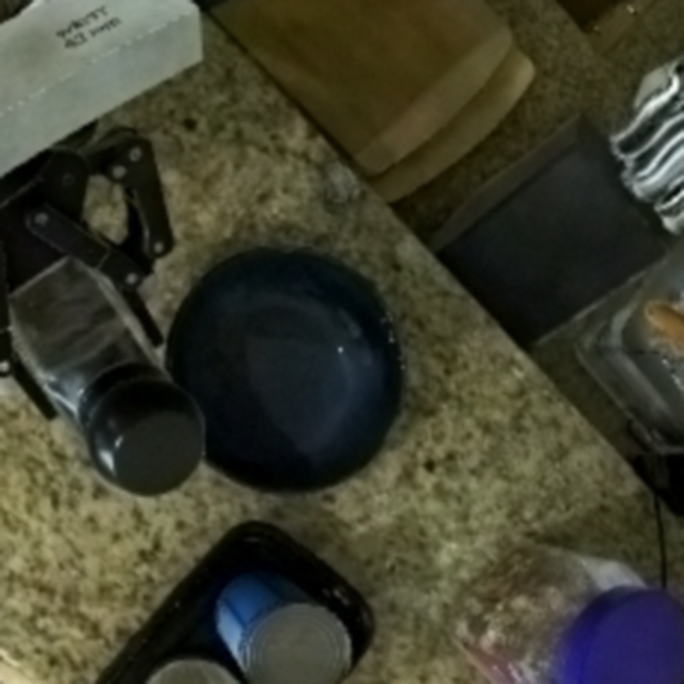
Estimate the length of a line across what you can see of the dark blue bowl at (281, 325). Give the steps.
Real span ~ 18.0 cm
Edges: (242, 253), (339, 484)
Span in pixels = sqrt((339 - 242)**2 + (484 - 253)**2) = 251 px
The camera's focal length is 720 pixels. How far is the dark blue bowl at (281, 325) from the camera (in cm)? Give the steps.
Depth = focal length * real span / span in pixels = 720 * 18.0 / 251 = 51.6 cm
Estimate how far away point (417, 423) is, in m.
0.601
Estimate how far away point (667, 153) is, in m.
0.614
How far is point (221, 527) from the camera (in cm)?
51.2
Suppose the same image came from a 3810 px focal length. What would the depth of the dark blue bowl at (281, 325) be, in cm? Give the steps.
Depth = focal length * real span / span in pixels = 3810 * 18.0 / 251 = 273.2 cm
